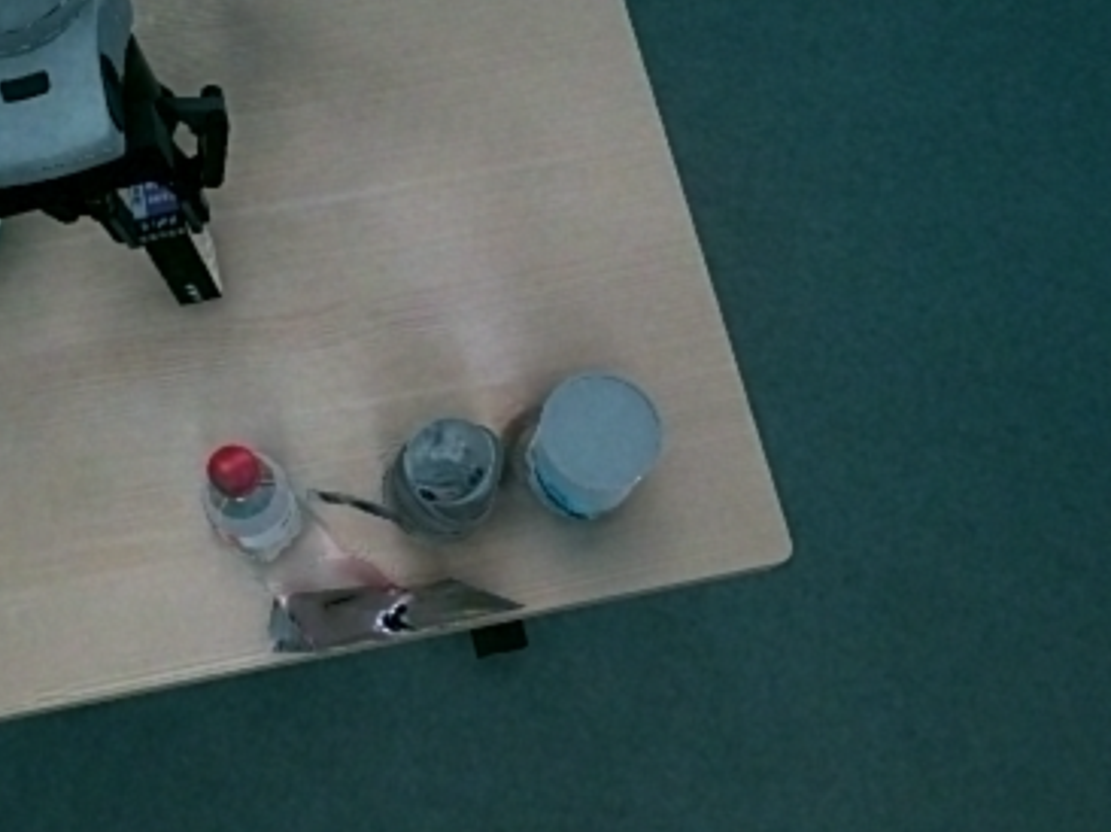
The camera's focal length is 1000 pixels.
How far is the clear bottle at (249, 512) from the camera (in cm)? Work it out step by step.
Physical size ≈ 5.0 cm
Edge pixels: (215, 531), (290, 491)
Apparent size = √((290 - 215)² + (531 - 491)²) = 85 px
Distance from the camera = focal length × physical size / apparent size = 1000 × 5.0 / 85 = 58.8 cm
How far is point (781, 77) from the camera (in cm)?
168.2
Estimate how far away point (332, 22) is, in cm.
77.9
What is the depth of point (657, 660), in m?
1.38
